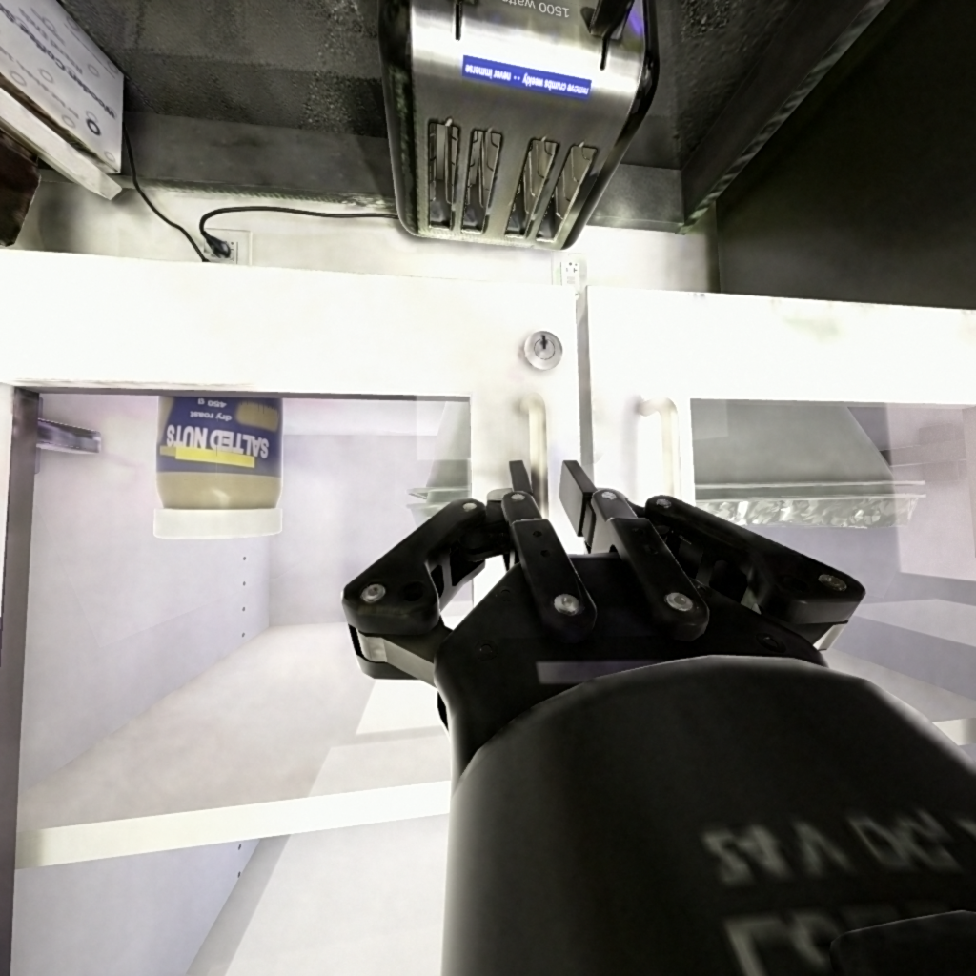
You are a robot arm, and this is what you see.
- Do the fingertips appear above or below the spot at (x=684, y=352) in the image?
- Below
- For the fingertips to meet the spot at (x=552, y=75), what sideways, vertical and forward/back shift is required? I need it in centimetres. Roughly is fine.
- Right by 5 centimeters; up by 28 centimeters; forward by 31 centimeters
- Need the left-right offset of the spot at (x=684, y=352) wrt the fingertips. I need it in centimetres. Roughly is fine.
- Right by 10 centimeters
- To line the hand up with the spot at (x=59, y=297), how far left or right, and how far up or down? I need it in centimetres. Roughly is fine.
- Left by 24 centimeters; up by 8 centimeters
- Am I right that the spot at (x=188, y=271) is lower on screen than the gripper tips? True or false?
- False
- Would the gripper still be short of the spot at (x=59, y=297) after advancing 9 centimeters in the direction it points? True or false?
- False
